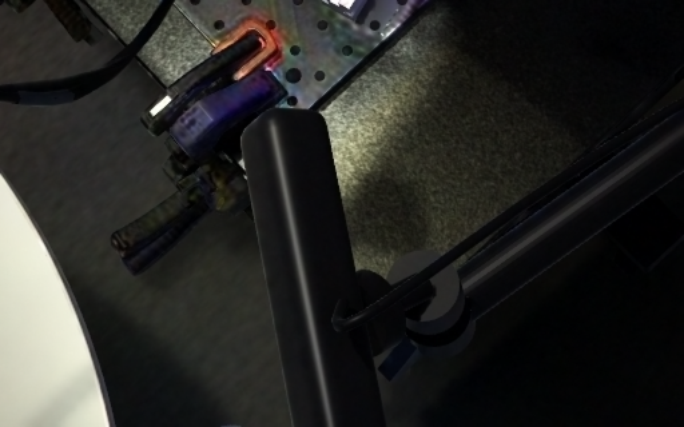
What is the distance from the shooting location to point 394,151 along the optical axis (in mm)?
1317

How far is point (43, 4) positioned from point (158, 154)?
0.227 meters

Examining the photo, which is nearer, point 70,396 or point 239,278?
point 70,396

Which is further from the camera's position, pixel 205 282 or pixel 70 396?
pixel 205 282

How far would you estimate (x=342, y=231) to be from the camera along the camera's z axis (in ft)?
2.533

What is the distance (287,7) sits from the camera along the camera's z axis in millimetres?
1338

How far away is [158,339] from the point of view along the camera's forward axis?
2103 mm

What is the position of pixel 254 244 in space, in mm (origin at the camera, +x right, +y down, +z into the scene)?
(-94, 34, 2114)

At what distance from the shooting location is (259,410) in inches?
81.47

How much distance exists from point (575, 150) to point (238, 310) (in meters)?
0.854

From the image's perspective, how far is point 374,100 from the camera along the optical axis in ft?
4.356

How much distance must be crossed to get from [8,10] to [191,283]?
39.0cm

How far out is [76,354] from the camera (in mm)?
1341

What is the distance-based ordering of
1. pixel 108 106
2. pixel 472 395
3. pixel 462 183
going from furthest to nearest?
pixel 108 106, pixel 472 395, pixel 462 183

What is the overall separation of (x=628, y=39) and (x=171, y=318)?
907 mm

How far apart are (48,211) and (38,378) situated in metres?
0.832

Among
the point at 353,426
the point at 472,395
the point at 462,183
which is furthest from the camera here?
the point at 472,395

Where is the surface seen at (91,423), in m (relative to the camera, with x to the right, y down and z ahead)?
(-0.170, 0.142, 1.327)

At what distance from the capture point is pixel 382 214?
4.292 ft

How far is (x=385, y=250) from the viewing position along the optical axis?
1.302m

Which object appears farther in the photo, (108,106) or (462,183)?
(108,106)

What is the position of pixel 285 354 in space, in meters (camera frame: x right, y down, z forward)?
(-0.022, 0.055, 0.761)

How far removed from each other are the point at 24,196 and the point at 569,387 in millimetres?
633
